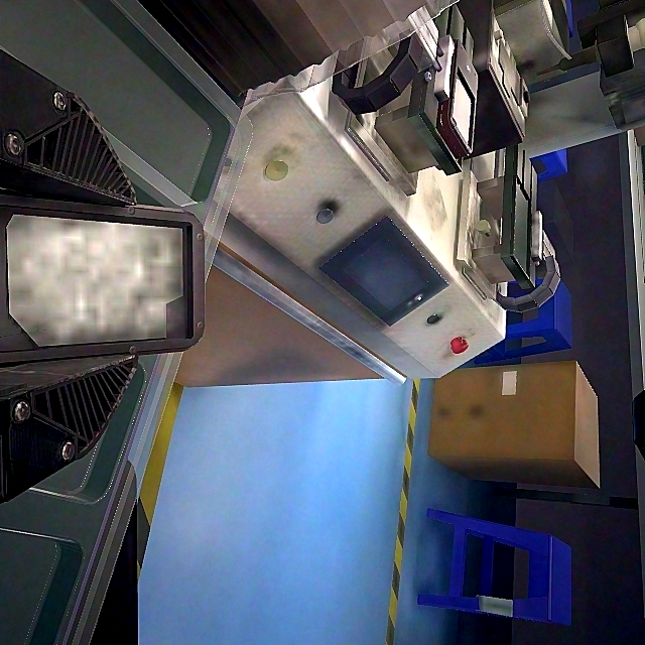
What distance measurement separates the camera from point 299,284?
2.022 feet

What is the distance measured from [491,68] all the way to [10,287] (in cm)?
57.6

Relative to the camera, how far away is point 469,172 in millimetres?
702

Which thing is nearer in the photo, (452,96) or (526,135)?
(452,96)

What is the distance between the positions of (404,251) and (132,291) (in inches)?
17.60

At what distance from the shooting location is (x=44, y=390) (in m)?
0.134

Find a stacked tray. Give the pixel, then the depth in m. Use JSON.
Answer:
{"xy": [307, 43], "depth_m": 0.302}

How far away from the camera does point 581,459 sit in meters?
1.848

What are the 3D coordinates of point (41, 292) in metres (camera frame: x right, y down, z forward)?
(-0.090, -0.009, 0.169)

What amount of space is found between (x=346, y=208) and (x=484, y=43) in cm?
26.3

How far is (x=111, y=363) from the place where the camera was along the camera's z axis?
0.169 metres

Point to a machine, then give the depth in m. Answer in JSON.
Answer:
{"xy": [514, 200], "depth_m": 0.660}

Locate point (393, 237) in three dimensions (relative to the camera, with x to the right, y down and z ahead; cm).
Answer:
(7.8, -9.3, 58.0)

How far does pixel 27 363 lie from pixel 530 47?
0.680m

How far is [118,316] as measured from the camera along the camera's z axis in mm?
187

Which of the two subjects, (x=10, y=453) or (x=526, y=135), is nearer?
(x=10, y=453)

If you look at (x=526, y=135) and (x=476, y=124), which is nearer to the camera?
(x=476, y=124)

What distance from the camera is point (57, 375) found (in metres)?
0.148

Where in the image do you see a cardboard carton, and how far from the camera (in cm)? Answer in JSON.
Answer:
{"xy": [495, 429], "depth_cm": 197.1}

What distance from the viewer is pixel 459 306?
0.710m
